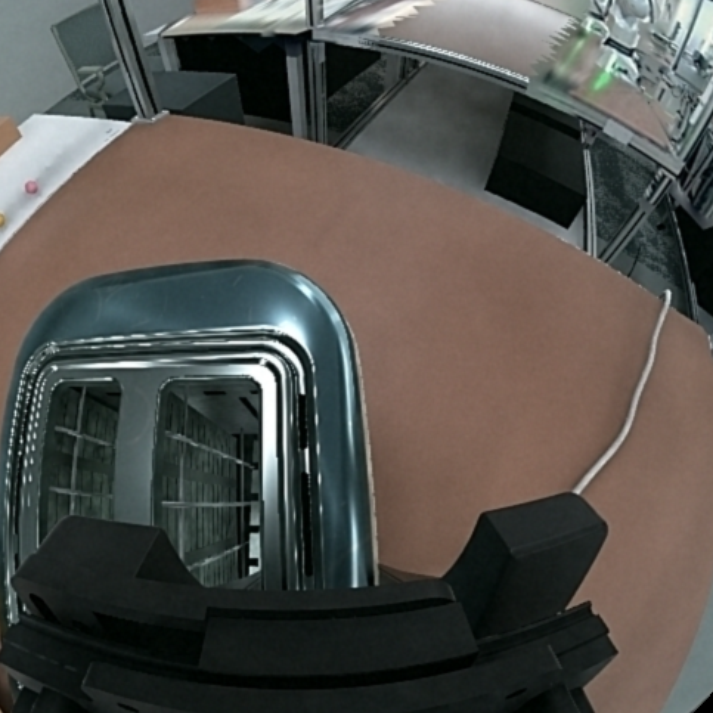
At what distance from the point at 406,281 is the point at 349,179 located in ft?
0.61

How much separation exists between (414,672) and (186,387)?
13.5 centimetres

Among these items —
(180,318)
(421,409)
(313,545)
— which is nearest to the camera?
(313,545)

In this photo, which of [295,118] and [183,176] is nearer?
[183,176]

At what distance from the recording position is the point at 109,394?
0.15 meters

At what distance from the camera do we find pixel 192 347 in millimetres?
124

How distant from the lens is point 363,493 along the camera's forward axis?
11.2cm

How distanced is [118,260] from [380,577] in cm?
46.7

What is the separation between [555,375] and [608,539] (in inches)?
7.53

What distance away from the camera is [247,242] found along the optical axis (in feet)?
1.36

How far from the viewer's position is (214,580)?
0.17 metres

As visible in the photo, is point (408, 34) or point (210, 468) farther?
point (408, 34)

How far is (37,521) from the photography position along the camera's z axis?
9.1 centimetres

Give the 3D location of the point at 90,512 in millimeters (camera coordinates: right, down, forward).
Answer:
(-124, 78, 134)

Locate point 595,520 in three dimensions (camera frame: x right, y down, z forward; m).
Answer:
(0.037, 0.025, 0.045)

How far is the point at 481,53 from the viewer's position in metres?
0.79

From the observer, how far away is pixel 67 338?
0.12 m
